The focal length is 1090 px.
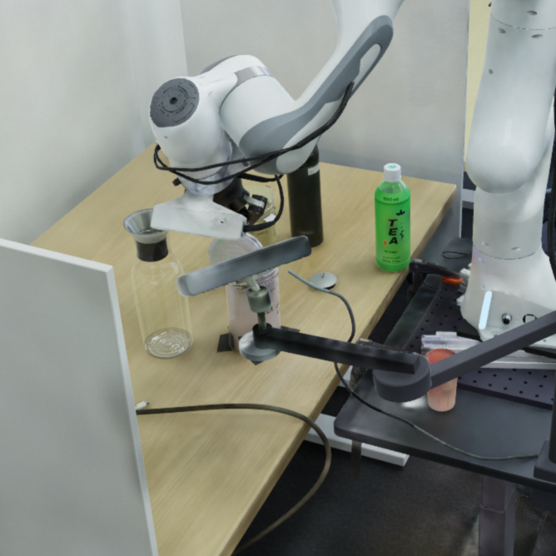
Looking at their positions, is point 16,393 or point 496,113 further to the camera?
point 496,113

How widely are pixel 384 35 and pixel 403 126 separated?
3.068ft

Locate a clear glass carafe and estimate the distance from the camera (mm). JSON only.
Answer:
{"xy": [170, 314], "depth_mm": 1812}

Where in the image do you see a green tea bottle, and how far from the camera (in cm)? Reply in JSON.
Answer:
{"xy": [391, 240], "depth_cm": 200.2}

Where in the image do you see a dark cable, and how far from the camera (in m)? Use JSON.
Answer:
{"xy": [141, 412], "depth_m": 1.739}

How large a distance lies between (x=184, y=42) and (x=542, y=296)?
1113mm

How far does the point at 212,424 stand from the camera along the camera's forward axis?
1725 mm

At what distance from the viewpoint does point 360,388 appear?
1.794m

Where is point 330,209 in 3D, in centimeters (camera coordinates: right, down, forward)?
(10.9, -14.2, 225.1)

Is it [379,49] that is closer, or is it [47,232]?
[379,49]

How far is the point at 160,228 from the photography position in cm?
153.8

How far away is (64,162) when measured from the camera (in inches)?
95.90

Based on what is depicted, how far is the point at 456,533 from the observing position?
2.498m

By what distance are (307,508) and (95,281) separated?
1.592 m

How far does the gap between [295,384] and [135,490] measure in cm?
55.8

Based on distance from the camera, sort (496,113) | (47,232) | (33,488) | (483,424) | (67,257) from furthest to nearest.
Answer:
(47,232), (483,424), (496,113), (33,488), (67,257)

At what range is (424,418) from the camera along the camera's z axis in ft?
5.647

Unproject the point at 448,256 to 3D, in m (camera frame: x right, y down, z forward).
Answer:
(0.327, -0.041, 2.095)

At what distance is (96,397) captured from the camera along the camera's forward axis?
121.6 cm

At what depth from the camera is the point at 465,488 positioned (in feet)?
8.568
